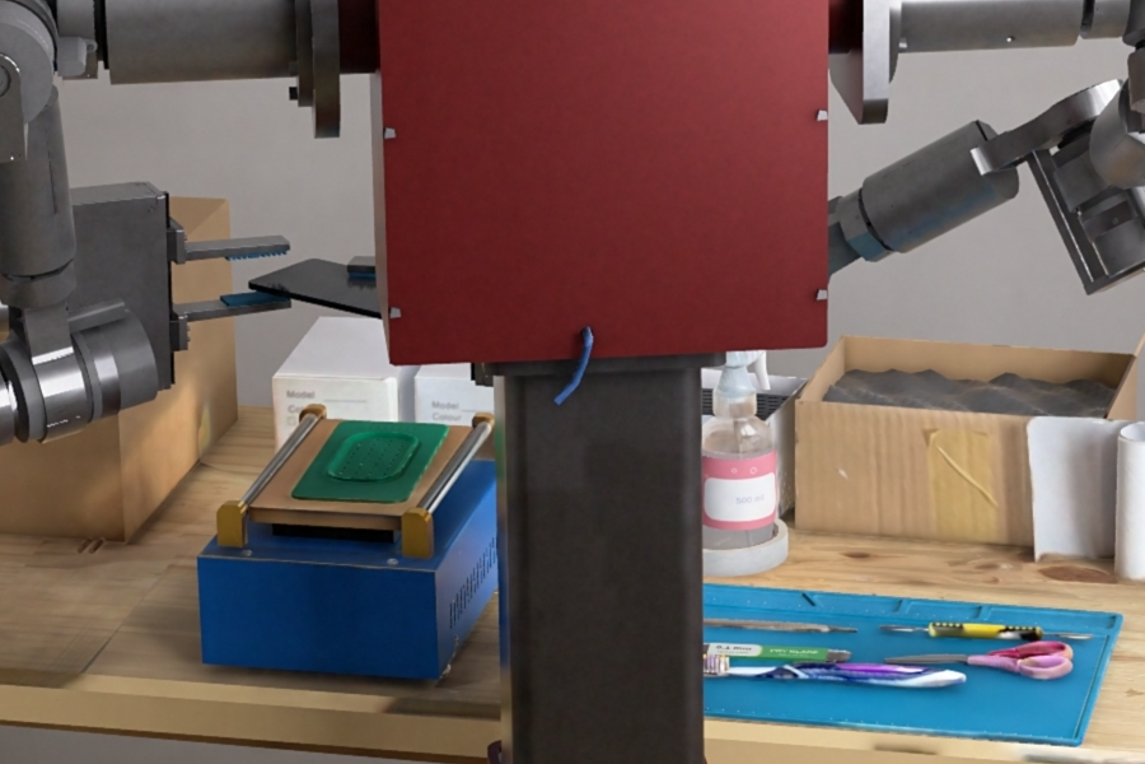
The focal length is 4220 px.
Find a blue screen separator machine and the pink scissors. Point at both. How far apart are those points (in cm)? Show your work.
Blue screen separator machine: pixel (286, 601), depth: about 293.2 cm
Pink scissors: pixel (1036, 656), depth: about 292.2 cm
Gap across the image: about 52.0 cm
Depth gap = 293.2 - 292.2 = 1.0 cm
Distance = sqrt(gap across the image^2 + depth gap^2) = sqrt(52.0^2 + 1.0^2) = 52.0 cm
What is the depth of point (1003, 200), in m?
2.87
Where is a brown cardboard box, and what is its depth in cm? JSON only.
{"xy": [898, 453], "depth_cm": 316.1}
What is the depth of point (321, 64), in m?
2.47
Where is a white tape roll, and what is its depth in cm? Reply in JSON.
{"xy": [746, 560], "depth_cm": 311.4}
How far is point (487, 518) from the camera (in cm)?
305.2
